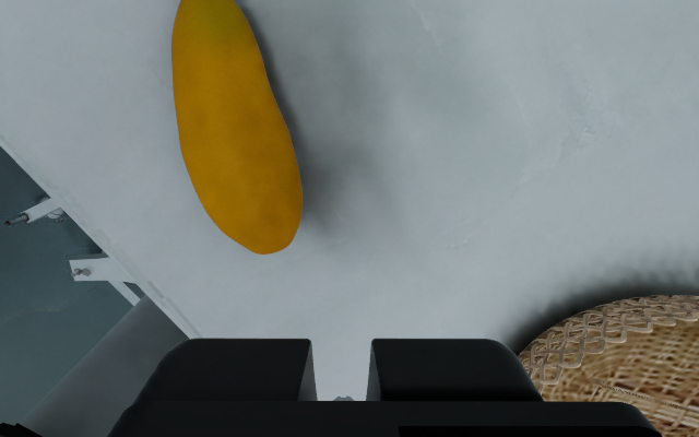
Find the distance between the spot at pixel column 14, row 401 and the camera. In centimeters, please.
117.9

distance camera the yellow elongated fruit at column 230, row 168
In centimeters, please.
17.3

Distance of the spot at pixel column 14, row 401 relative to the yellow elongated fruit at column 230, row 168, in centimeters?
158.2

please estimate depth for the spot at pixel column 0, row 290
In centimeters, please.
105.8

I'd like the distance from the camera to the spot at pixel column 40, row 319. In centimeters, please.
109.3

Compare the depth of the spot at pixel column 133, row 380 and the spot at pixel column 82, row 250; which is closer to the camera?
spot at pixel column 133, row 380

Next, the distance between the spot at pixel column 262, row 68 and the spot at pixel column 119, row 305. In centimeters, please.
116.9

